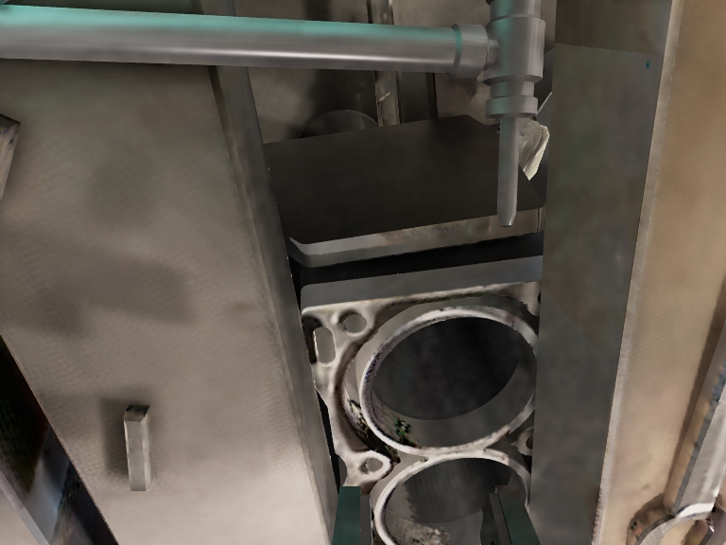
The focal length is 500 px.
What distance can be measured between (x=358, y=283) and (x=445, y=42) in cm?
13.7

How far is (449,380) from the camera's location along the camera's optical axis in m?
0.31

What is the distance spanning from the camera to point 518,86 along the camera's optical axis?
0.375ft

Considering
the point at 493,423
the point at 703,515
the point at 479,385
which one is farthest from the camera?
the point at 479,385

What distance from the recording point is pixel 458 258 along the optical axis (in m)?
0.25

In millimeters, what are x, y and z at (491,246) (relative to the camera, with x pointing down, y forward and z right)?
(-13, 255, 65)

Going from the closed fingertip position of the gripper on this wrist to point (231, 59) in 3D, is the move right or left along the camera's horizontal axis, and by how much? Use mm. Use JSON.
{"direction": "left", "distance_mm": 41}

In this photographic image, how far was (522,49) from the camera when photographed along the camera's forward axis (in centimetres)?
11.1

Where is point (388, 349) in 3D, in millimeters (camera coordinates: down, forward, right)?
(35, 230, 12)

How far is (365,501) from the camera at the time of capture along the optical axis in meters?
0.10

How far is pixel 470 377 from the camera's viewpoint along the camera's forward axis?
30.3cm

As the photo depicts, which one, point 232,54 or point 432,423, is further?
point 432,423

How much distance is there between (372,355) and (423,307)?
0.03 metres

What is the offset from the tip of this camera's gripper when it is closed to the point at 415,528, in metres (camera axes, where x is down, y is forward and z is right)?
(0.108, 0.207, 0.019)

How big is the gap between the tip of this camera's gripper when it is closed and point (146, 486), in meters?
0.10

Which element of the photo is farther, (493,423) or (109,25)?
(493,423)

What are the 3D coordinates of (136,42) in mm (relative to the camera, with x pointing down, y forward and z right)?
(-45, 98, -44)

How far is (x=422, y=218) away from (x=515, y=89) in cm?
13.9

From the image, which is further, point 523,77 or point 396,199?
point 396,199

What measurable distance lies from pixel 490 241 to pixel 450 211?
0.03 m

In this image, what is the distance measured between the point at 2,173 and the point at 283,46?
0.07m

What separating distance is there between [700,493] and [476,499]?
0.542 ft

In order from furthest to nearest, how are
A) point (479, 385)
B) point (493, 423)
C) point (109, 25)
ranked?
point (479, 385), point (493, 423), point (109, 25)

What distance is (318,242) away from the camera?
0.24 meters

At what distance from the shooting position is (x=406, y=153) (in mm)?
362

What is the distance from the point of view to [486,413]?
27.6cm

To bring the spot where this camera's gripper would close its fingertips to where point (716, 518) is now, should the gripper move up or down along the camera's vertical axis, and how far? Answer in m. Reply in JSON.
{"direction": "down", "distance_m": 0.044}
